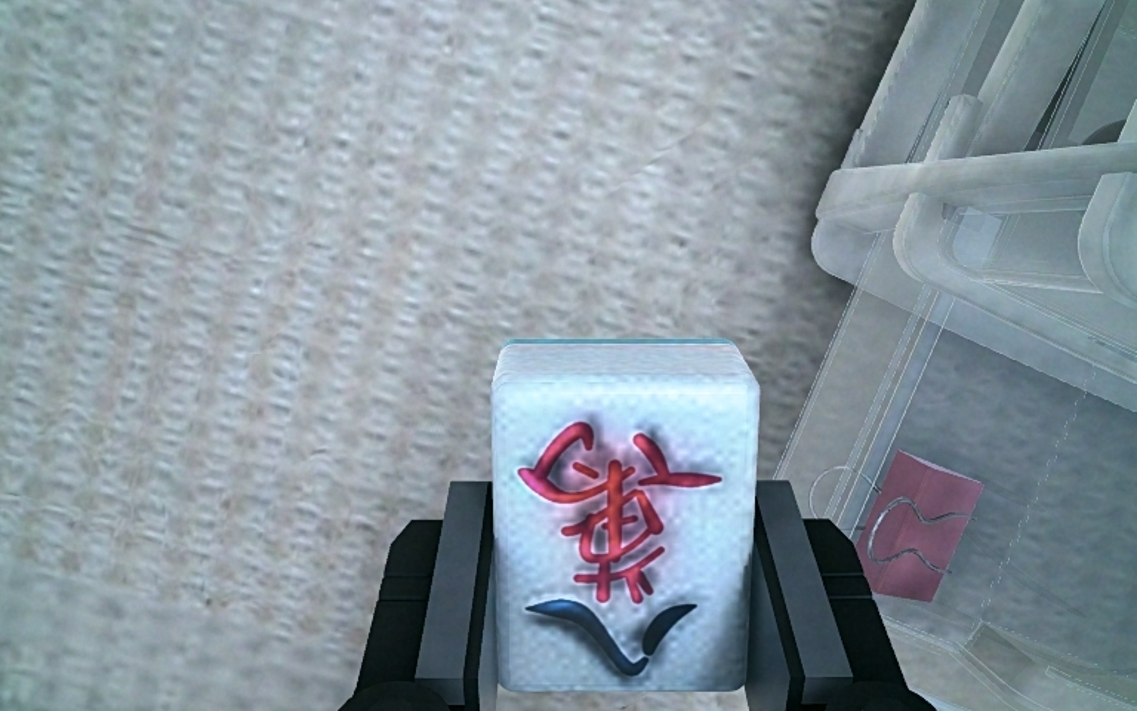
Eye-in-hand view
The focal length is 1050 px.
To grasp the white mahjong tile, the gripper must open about 3 cm.
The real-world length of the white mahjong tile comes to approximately 4 cm.
